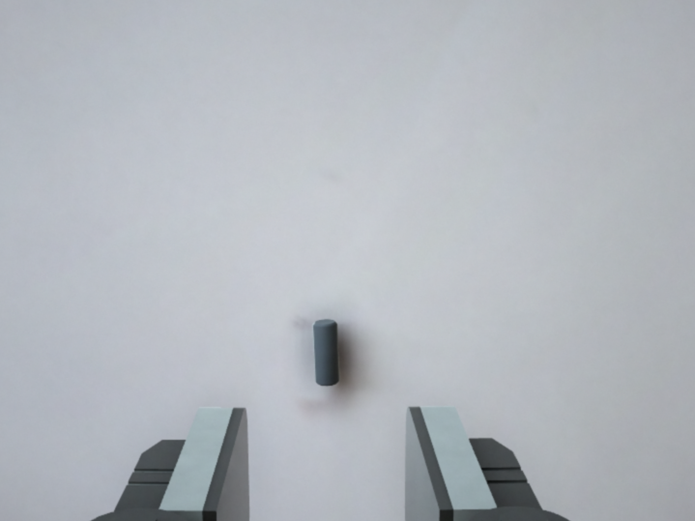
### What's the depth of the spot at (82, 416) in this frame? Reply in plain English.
Roughly 21.8 centimetres.

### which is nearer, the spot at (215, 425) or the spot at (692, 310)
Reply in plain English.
It's the spot at (215, 425).

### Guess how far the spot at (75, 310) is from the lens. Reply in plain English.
The spot at (75, 310) sits about 21.3 centimetres away.

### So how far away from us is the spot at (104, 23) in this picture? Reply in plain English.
Approximately 20.1 centimetres.

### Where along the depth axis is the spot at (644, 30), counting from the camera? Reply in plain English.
20.3 centimetres, roughly.

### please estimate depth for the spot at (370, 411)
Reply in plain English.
Maybe 21.9 centimetres.

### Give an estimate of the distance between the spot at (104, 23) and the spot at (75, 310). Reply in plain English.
~5.7 centimetres

